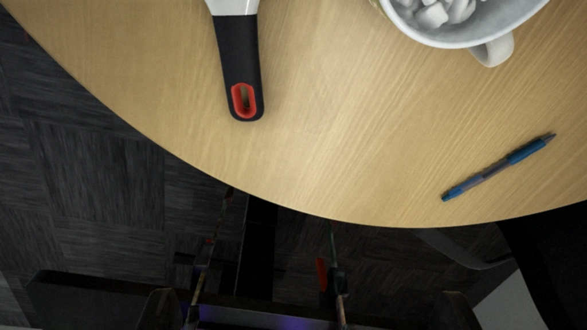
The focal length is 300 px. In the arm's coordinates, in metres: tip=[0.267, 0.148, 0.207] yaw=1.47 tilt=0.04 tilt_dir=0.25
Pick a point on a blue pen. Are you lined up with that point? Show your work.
Blue pen: pixel (488, 174)
Spot straight below the gripper: (294, 73)
Error right in the image ≈ 0.229 m
Error up in the image ≈ -0.120 m
Image right, in the arm's axes = (cos(yaw), sin(yaw)) = (cos(1.47), sin(1.47)) = (0.101, 0.995)
Image up, in the arm's axes = (-sin(yaw), cos(yaw)) = (-0.995, 0.101)
Move = error right × image right + error up × image up = 0.229 × (0.101, 0.995) + (-0.120) × (-0.995, 0.101) = (0.143, 0.216) m
New position = tip + move = (0.267, 0.148) + (0.143, 0.216) = (0.410, 0.364) m
Length of the move = √(0.143² + 0.216²) = 0.259 m
Lined up (within 0.02 m)? 0.259 ≥ 0.02, so no
